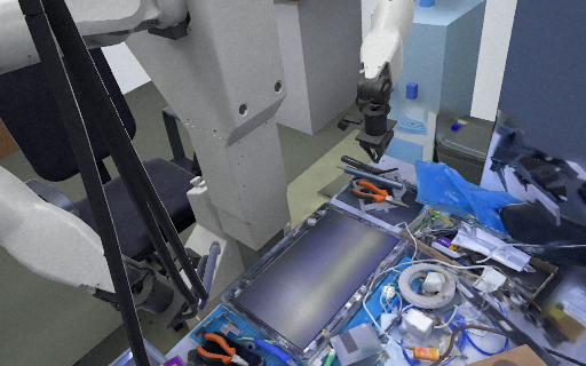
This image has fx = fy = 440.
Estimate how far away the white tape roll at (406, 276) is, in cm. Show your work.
True size ≈ 11.7 cm
Edge pixels: (398, 285), (455, 285)
Apparent size = 455 - 398 = 57 px
Depth = focal length × true size / apparent size = 440 × 11.7 / 57 = 90.3 cm
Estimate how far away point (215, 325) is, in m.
0.96
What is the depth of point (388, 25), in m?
1.09
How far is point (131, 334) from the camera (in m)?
0.37
